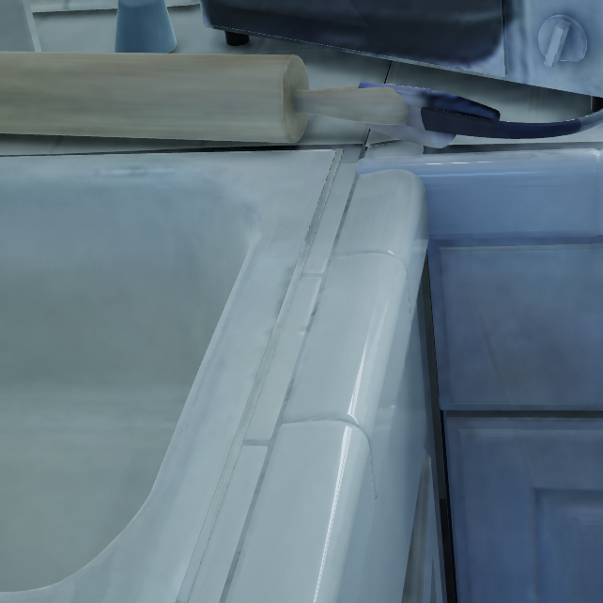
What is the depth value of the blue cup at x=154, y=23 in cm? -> Looks like 107.5 centimeters.
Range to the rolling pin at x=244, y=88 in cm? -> Depth: 88.5 centimeters.
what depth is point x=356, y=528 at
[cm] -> Its depth is about 60.5 centimeters.
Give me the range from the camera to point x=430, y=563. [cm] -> It's about 91.8 centimeters away.
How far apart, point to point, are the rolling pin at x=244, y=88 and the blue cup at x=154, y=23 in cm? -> Estimated: 22.2 centimeters.
